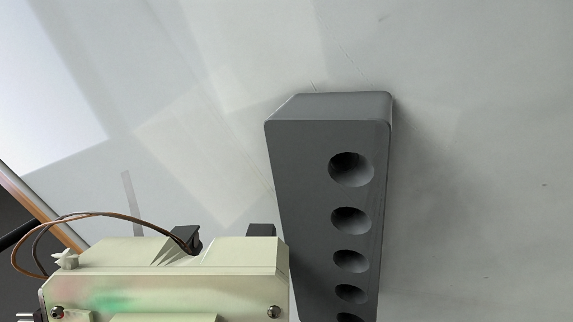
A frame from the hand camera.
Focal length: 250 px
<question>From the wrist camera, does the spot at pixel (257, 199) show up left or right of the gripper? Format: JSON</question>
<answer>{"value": "left"}</answer>
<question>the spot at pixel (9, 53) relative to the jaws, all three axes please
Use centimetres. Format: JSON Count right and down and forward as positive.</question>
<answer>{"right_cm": -21.4, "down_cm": -11.6, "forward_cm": 7.2}</answer>
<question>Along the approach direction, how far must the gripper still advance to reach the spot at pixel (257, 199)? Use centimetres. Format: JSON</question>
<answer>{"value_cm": 3.8}</answer>
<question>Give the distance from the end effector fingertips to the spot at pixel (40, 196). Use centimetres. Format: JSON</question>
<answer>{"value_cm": 34.6}</answer>
